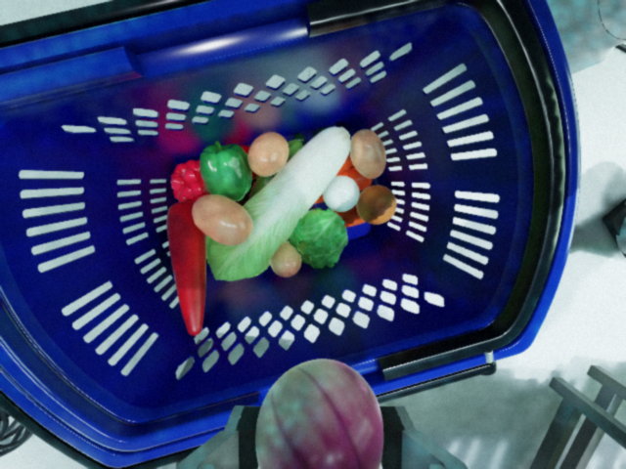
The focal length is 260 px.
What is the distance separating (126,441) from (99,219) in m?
0.219

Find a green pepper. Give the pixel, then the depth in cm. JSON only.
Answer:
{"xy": [216, 170], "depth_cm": 36.2}

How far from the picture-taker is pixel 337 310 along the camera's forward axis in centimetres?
60.0

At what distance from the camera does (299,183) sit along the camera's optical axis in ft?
1.282

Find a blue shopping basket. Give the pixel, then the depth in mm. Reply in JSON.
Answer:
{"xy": [39, 77], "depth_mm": 156}

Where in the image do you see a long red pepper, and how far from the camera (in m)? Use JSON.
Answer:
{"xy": [185, 276], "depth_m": 0.347}

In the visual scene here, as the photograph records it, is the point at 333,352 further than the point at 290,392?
Yes

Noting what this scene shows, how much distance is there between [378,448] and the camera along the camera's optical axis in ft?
0.343

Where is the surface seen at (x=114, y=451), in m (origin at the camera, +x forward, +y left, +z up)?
(0.225, 0.169, -0.186)

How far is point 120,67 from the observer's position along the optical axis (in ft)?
0.523

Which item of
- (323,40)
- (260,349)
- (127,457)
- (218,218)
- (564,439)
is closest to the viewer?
(323,40)

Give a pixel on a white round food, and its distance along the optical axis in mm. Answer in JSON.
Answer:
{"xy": [344, 199], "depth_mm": 416}

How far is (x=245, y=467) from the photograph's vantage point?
0.114 metres

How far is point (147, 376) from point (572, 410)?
942mm

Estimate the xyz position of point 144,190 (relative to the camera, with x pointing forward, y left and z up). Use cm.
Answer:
(36.8, 23.5, 6.2)

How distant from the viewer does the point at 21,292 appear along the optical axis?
0.212 metres

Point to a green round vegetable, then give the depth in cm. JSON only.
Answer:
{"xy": [325, 238], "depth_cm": 39.7}

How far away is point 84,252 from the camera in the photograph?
1.693ft

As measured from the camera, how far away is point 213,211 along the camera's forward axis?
1.138 feet

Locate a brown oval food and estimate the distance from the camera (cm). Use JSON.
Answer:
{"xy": [266, 154], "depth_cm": 36.7}

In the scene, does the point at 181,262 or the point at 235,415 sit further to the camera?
the point at 181,262

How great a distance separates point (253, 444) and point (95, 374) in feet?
0.710

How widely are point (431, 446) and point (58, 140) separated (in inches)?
13.24
